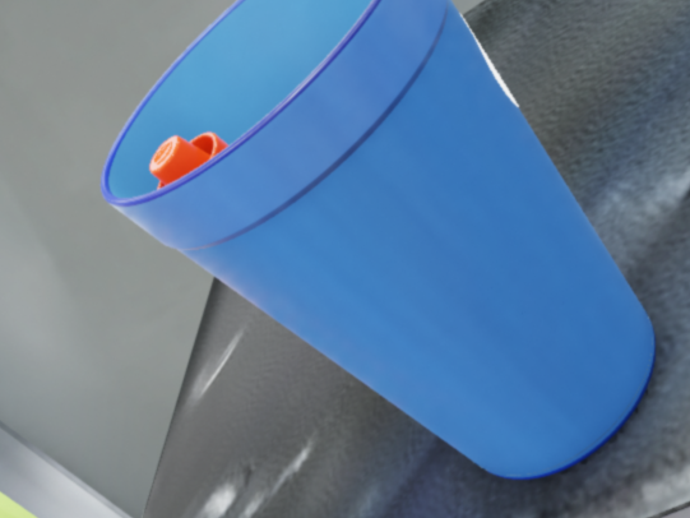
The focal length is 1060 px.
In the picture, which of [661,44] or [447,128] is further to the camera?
[661,44]

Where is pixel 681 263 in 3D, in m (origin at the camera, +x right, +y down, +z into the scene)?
(0.089, 0.001, 0.277)

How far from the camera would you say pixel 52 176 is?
697mm

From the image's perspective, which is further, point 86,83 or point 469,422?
point 86,83

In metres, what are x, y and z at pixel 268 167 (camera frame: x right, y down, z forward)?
(-0.014, -0.017, 0.193)

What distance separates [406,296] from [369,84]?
4.6 centimetres

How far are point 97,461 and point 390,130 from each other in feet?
2.087

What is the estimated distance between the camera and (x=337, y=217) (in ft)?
0.664

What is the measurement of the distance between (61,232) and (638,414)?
1.737 ft

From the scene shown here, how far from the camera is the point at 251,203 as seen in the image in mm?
198

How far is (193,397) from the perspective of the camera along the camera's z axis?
1.363 feet

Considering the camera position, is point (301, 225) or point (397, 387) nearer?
point (301, 225)

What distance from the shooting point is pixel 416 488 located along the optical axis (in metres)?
0.290

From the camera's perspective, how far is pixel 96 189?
0.707m

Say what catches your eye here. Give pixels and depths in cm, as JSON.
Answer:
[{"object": "blue plastic cup", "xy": [472, 231], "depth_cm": 21.4}]

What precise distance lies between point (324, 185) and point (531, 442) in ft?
0.292

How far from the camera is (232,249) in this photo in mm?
210

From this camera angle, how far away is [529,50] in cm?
42.1
